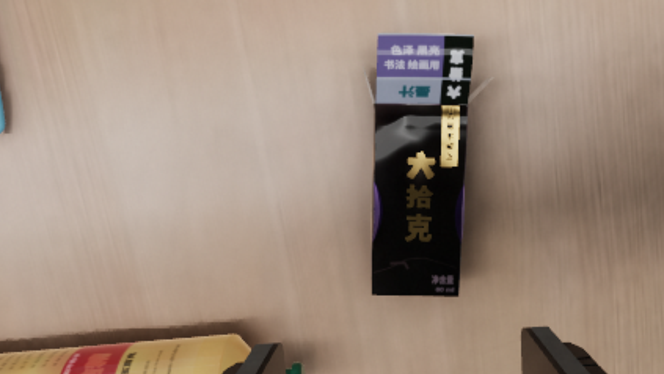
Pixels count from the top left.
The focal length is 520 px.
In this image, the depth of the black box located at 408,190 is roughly 28.2cm.
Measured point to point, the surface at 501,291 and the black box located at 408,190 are 9.8cm apart.
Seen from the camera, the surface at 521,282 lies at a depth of 31.5cm.
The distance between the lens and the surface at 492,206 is 31.1cm.
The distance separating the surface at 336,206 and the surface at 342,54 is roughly 9.0cm.
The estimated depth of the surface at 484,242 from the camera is 31.4cm.
